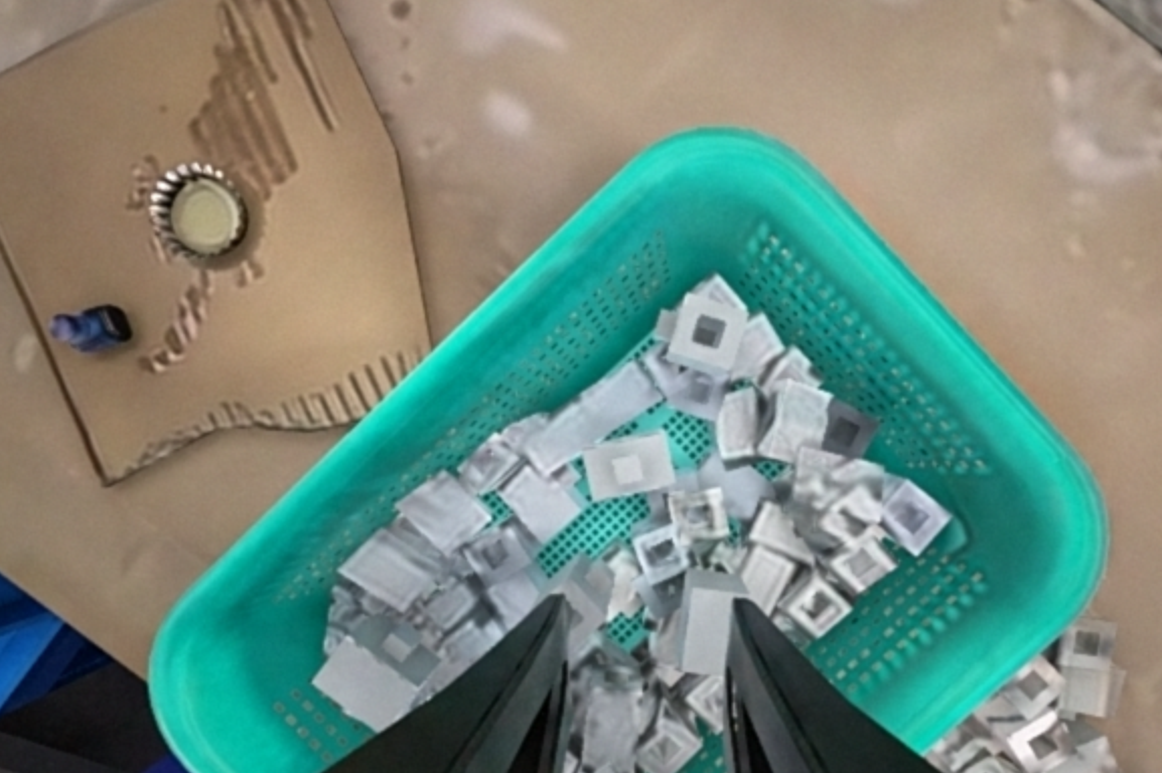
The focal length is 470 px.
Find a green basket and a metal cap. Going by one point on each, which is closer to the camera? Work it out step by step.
Green basket: pixel (1003, 504), depth ≈ 12.8 cm
Metal cap: pixel (190, 212), depth ≈ 16.3 cm
Comparison: 12.8 < 16.3
Closer: green basket
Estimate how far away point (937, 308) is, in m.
0.11
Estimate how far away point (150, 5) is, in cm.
16.3
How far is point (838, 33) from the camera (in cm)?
16.4
